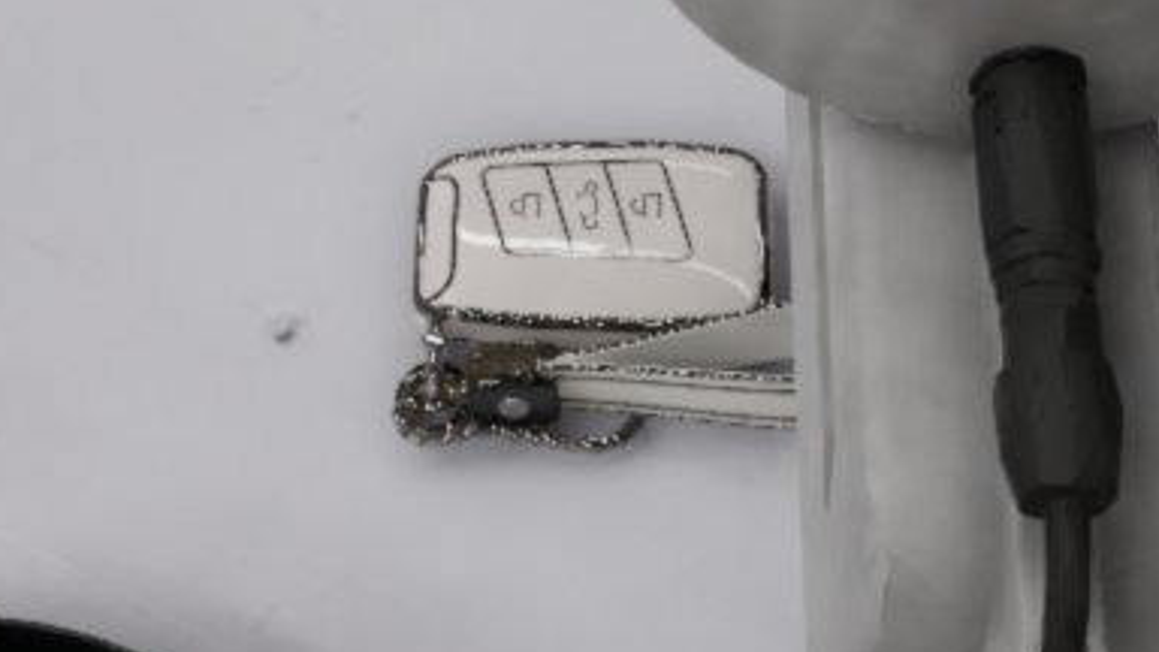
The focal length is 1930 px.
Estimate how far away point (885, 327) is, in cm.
19.4
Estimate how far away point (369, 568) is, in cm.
35.1
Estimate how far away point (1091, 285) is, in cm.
17.9
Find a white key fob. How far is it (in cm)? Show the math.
Location: (599, 230)
Endpoints: (414, 298), (771, 298)
Apparent size = 771 - 414 = 357 px
True size ≈ 6.7 cm
Depth = focal length × true size / apparent size = 1930 × 6.7 / 357 = 36.2 cm
